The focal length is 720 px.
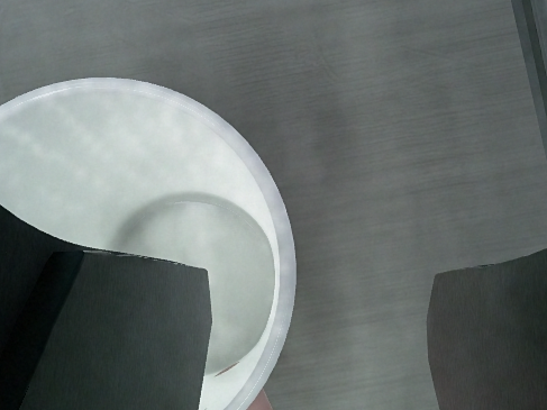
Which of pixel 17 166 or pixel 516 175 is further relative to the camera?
pixel 516 175

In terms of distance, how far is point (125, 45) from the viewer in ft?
0.900

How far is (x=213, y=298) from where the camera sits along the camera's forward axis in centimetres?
25.3

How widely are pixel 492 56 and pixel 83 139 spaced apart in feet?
0.512

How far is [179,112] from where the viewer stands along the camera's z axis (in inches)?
6.17

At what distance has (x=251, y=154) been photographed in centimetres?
15.1

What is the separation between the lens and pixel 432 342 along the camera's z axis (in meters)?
0.109

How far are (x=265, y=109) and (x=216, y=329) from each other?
3.22 inches

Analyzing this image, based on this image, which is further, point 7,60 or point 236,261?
point 7,60

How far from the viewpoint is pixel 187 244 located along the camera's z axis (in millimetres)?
257

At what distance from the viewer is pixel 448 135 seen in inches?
10.23

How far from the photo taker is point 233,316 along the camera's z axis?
0.827 ft

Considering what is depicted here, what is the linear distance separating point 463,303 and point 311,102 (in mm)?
182

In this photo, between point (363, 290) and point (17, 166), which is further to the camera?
point (363, 290)

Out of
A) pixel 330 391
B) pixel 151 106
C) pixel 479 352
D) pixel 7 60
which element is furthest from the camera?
pixel 7 60

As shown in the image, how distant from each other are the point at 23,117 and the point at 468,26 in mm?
171

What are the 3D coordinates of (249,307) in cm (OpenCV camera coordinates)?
(-0.8, 3.6, 25.2)

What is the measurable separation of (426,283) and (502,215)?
0.121 feet

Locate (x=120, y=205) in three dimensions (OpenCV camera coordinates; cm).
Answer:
(-5.0, 0.0, 23.9)

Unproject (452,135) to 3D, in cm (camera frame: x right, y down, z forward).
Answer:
(6.5, -2.5, 26.0)

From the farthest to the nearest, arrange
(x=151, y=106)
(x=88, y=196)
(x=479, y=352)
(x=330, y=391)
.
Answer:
(x=330, y=391), (x=88, y=196), (x=151, y=106), (x=479, y=352)

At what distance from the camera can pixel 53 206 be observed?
0.663 feet

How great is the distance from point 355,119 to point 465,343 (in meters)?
0.180
